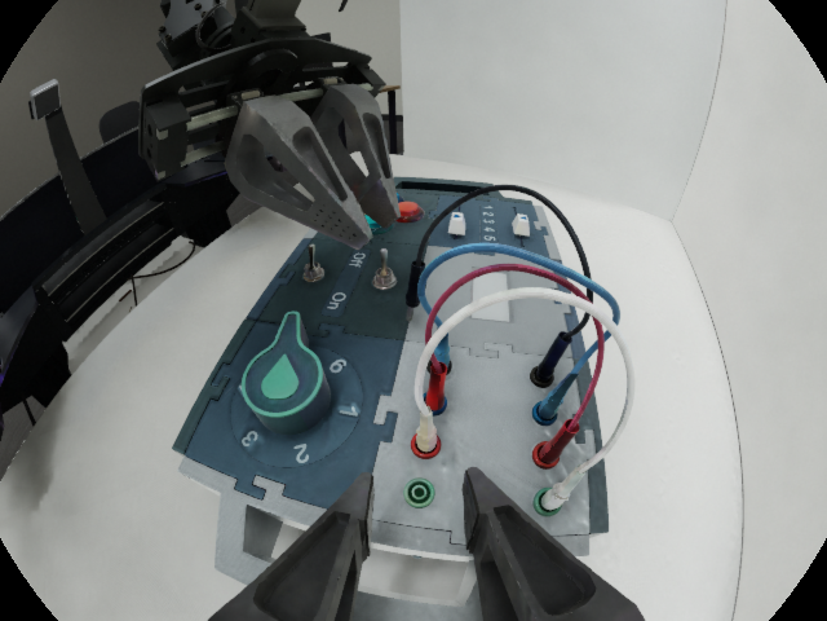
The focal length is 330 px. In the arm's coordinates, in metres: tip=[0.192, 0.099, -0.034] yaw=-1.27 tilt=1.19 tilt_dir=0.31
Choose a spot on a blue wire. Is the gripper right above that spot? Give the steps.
Blue wire: pixel (420, 293)
Spot straight below the gripper: (419, 502)
Error right in the picture ≈ 0.001 m
Error up in the picture ≈ 0.066 m
Picture right, in the arm's axes = (cos(yaw), sin(yaw)) = (cos(-1.27), sin(-1.27)) = (0.296, -0.955)
Picture up, in the arm's axes = (-sin(yaw), cos(yaw)) = (0.955, 0.296)
Move = error right * picture right + error up * picture up = 0.001 * (0.296, -0.955) + 0.066 * (0.955, 0.296) = (0.063, 0.019) m
New position = tip + move = (0.192, 0.099) + (0.063, 0.019) = (0.255, 0.118) m
Distance to move = sqrt(0.063^2 + 0.019^2) = 0.066 m
Lined up (within 0.02 m)? 0.066 >= 0.02, so no
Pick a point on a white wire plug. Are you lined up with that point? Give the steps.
White wire plug: pixel (428, 427)
Spot straight below the gripper: (419, 502)
Error right in the picture ≈ 0.004 m
Error up in the picture ≈ 0.025 m
Picture right, in the arm's axes = (cos(yaw), sin(yaw)) = (cos(-1.27), sin(-1.27)) = (0.296, -0.955)
Picture up, in the arm's axes = (-sin(yaw), cos(yaw)) = (0.955, 0.296)
Move = error right * picture right + error up * picture up = 0.004 * (0.296, -0.955) + 0.025 * (0.955, 0.296) = (0.025, 0.004) m
New position = tip + move = (0.192, 0.099) + (0.025, 0.004) = (0.217, 0.103) m
Distance to move = sqrt(0.025^2 + 0.004^2) = 0.025 m
Lined up (within 0.02 m)? 0.025 >= 0.02, so no
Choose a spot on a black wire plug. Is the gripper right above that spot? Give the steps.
Black wire plug: pixel (544, 365)
Spot straight below the gripper: (419, 502)
Error right in the picture ≈ 0.064 m
Error up in the picture ≈ 0.061 m
Picture right, in the arm's axes = (cos(yaw), sin(yaw)) = (cos(-1.27), sin(-1.27)) = (0.296, -0.955)
Picture up, in the arm's axes = (-sin(yaw), cos(yaw)) = (0.955, 0.296)
Move = error right * picture right + error up * picture up = 0.064 * (0.296, -0.955) + 0.061 * (0.955, 0.296) = (0.077, -0.043) m
New position = tip + move = (0.192, 0.099) + (0.077, -0.043) = (0.269, 0.056) m
Distance to move = sqrt(0.077^2 + (-0.043)^2) = 0.088 m
Lined up (within 0.02 m)? 0.088 >= 0.02, so no
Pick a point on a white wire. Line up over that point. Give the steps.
White wire: pixel (570, 300)
Spot straight below the gripper: (419, 502)
Error right in the picture ≈ 0.040 m
Error up in the picture ≈ 0.028 m
Picture right, in the arm's axes = (cos(yaw), sin(yaw)) = (cos(-1.27), sin(-1.27)) = (0.296, -0.955)
Picture up, in the arm's axes = (-sin(yaw), cos(yaw)) = (0.955, 0.296)
Move = error right * picture right + error up * picture up = 0.040 * (0.296, -0.955) + 0.028 * (0.955, 0.296) = (0.039, -0.030) m
New position = tip + move = (0.192, 0.099) + (0.039, -0.030) = (0.231, 0.069) m
Distance to move = sqrt(0.039^2 + (-0.030)^2) = 0.049 m
Lined up before the move (within 0.02 m)? 0.049 >= 0.02, so no
